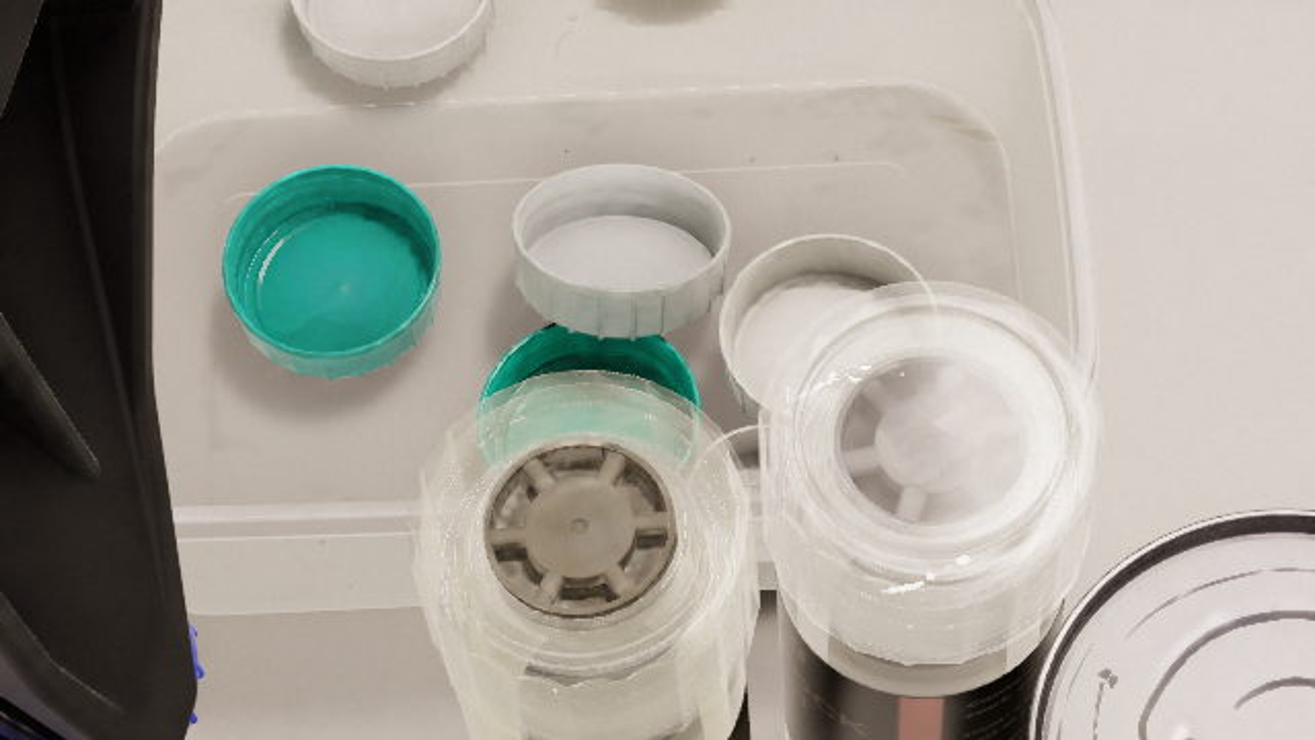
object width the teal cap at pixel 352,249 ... 1.6 inches
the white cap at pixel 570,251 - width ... 1.5 inches
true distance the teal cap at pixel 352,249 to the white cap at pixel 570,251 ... 1.7 inches
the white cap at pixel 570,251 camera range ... 23.0 inches
